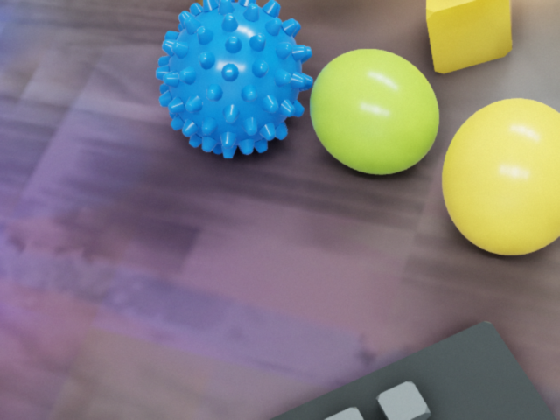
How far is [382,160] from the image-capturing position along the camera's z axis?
1.146 ft

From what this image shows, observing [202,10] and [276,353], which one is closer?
[276,353]

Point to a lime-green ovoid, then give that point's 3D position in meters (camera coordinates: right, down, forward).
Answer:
(380, 120), at (0.033, -0.030, 0.341)

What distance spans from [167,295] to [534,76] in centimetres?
16.0

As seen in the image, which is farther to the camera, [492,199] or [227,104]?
[227,104]

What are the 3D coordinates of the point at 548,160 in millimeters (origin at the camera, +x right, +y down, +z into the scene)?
(82, -15, 312)

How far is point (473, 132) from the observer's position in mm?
322

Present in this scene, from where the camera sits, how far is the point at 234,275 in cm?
36.5

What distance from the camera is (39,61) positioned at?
440mm

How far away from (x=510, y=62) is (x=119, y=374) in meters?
0.19

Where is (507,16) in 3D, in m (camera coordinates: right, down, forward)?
(0.083, -0.071, 0.375)

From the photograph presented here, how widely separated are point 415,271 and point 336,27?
0.12 m

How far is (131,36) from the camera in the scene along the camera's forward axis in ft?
1.44

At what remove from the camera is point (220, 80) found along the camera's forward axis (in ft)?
1.15

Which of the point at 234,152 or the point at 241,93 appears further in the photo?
the point at 234,152

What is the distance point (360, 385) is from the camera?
1.046ft

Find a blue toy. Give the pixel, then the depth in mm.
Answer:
[220,47], 351 mm

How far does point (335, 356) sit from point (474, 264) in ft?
0.19

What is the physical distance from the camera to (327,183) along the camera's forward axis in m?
0.38
